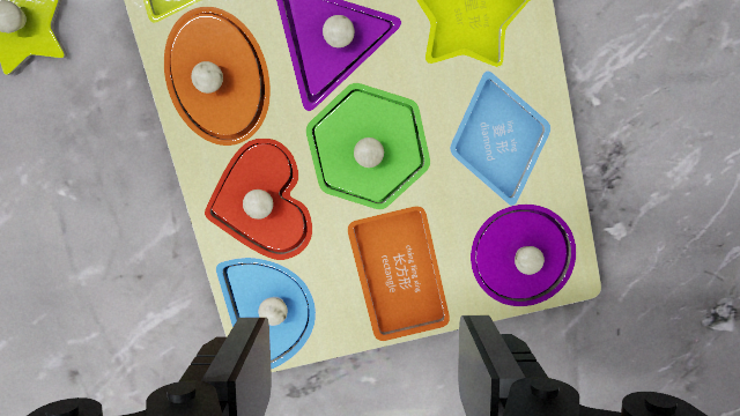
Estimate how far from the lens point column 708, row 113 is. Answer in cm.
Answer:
28.6 cm
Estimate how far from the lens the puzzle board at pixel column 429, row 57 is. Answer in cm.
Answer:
27.4 cm
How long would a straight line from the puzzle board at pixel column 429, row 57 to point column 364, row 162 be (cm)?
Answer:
5.4 cm
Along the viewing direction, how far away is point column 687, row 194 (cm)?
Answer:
29.3 cm
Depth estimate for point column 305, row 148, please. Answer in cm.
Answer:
28.0 cm
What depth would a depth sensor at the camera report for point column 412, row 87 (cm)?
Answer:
27.6 cm
